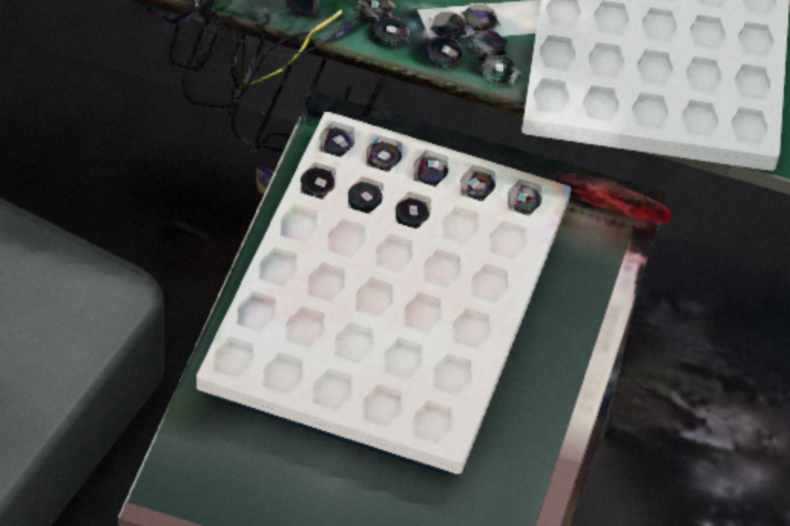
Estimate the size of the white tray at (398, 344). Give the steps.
True span: about 35.1 cm
Edges: (262, 240), (513, 339)
Apparent span = sqrt((513 - 262)^2 + (339 - 240)^2) = 270 px
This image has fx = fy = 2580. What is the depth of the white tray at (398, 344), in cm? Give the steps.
Depth = focal length * true span / apparent span = 2580 * 35.1 / 270 = 335.4 cm
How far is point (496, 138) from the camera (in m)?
4.33
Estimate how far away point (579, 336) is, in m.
3.33
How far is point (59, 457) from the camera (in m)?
3.61
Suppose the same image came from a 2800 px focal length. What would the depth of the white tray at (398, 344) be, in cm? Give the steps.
Depth = focal length * true span / apparent span = 2800 * 35.1 / 270 = 364.0 cm
